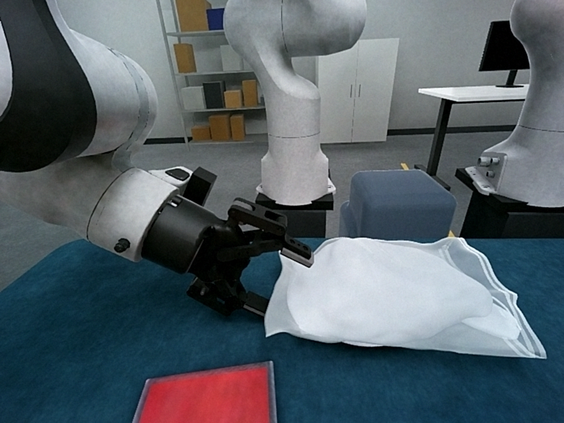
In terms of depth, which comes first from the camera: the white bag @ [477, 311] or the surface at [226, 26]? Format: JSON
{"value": "white bag @ [477, 311]"}
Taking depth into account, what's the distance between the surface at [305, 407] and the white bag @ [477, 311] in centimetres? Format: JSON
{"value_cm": 19.9}
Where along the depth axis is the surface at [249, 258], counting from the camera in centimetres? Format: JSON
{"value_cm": 29.8}
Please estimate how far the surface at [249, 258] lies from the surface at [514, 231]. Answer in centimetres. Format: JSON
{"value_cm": 57.9}
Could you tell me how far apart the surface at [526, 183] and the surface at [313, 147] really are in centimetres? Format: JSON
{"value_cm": 42.2}
